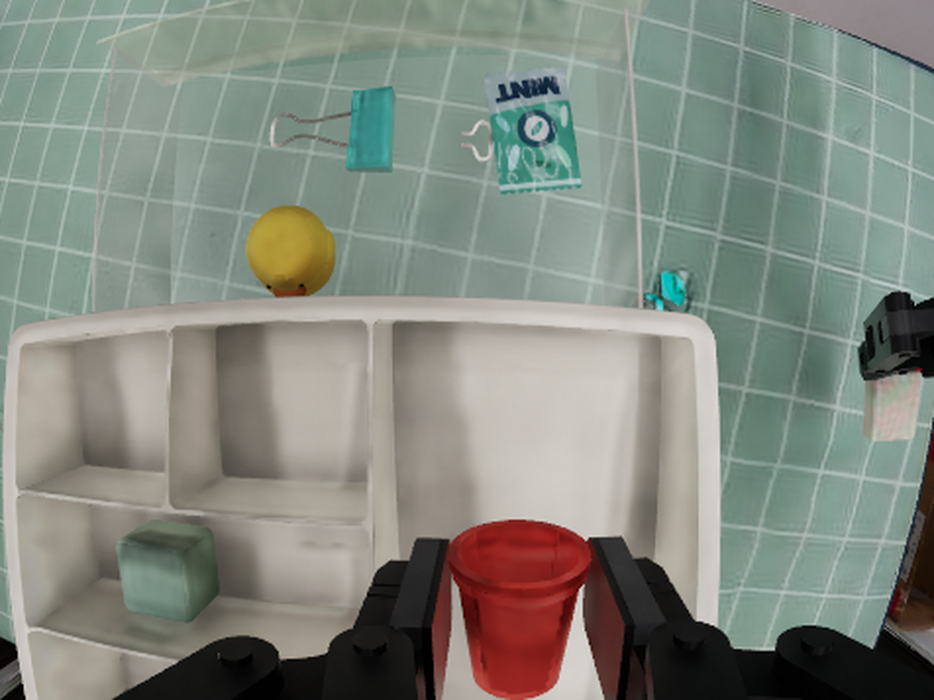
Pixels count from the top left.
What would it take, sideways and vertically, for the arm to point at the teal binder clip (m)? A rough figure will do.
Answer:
0.06m left and 0.13m up in the gripper's own frame.
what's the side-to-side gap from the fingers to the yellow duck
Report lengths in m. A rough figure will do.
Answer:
It's 0.08m left.
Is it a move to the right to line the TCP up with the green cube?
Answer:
No.
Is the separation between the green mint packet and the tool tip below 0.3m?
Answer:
Yes.
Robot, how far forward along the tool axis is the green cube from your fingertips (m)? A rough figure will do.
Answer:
About 0.04m along the axis.
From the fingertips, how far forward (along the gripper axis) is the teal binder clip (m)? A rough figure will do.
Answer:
About 0.13m, forward only.
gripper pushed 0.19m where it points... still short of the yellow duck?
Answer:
No.
